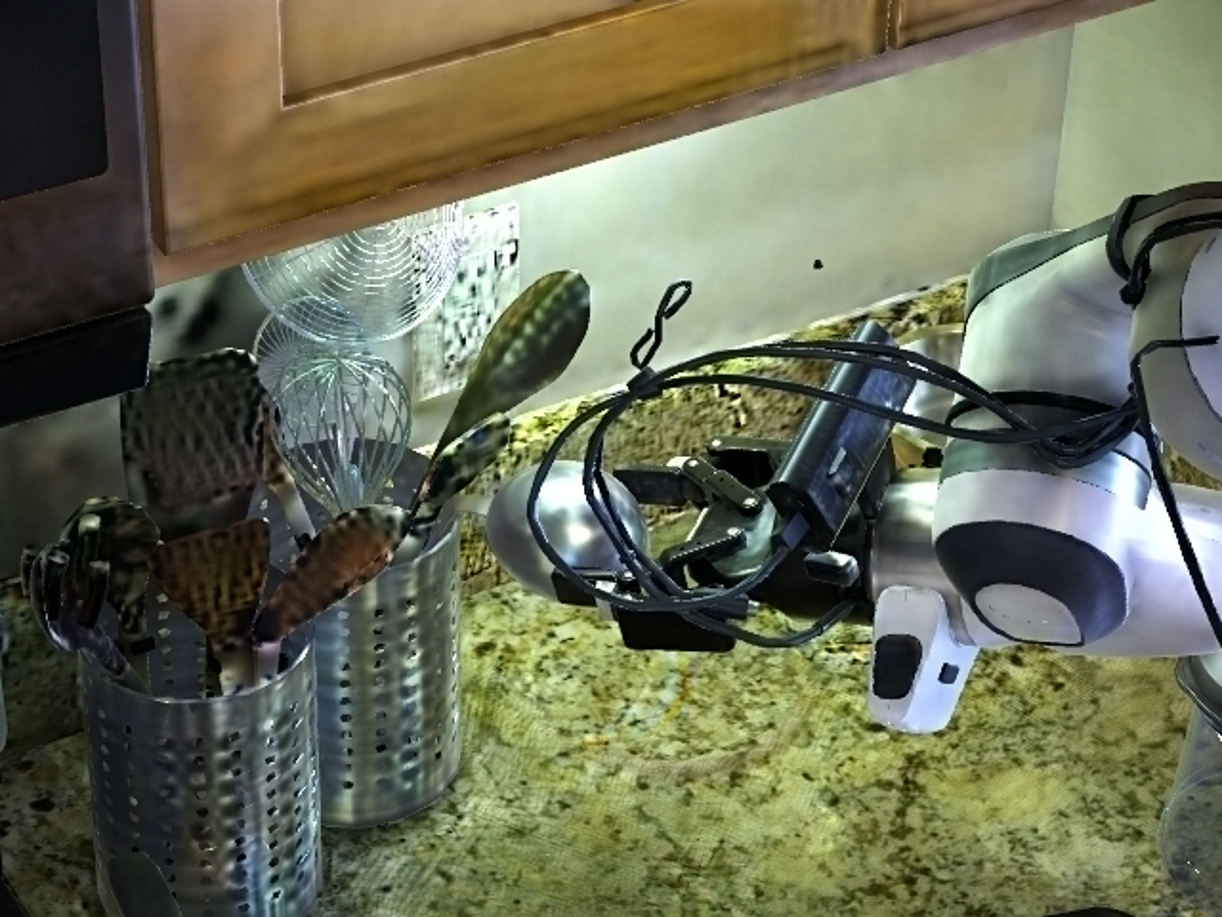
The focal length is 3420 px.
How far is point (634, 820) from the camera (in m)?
1.879
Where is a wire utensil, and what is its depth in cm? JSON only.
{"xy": [335, 344], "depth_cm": 181.4}
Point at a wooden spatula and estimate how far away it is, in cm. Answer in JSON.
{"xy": [207, 574], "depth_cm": 171.3}
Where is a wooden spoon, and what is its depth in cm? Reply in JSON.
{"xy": [352, 541], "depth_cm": 172.0}
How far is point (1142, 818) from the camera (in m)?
1.883
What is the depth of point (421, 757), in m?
1.855
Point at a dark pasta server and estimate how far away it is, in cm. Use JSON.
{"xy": [71, 610], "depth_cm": 164.2}
